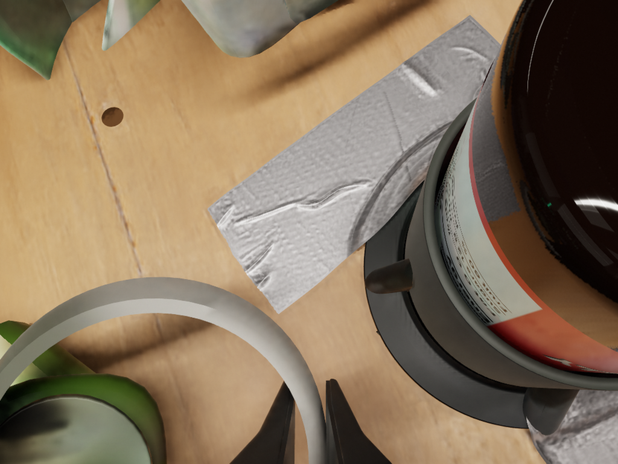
| sensor-to-point at <303, 452> distance | 19.7 cm. |
| est. distance the point at <583, 268> to the point at <558, 41> | 2.9 cm. |
| the point at <525, 400> to the point at <264, 37> dist | 14.1 cm. |
| the point at <264, 37> depth from viewpoint | 18.4 cm. |
| the point at <558, 41> depth estimate | 7.6 cm. |
| nearer the camera, the point at <98, 147> or the point at <525, 400> | The point at <525, 400>. |
| camera-to-point at <236, 396> distance | 20.3 cm. |
